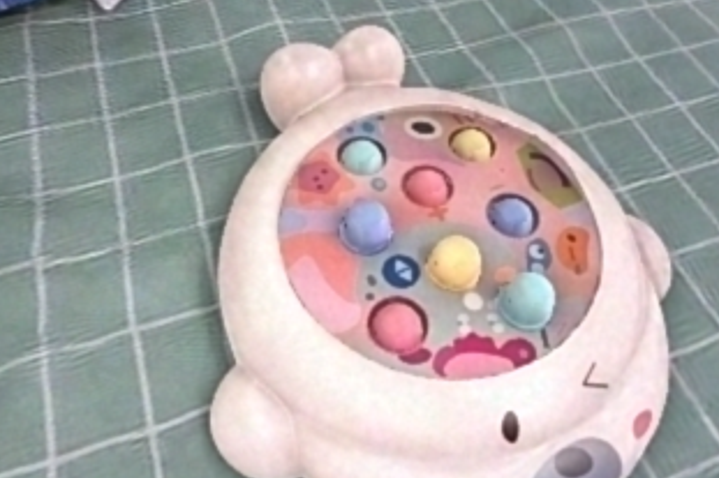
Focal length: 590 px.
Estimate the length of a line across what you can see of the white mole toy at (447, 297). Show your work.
Physical span ≈ 19.6 cm
Opposite edges: (222, 243), (667, 350)
Span in the image = √((667 - 222)² + (350 - 243)²) = 458 px
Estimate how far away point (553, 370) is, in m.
0.223
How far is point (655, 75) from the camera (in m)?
0.402
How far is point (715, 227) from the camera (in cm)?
33.0
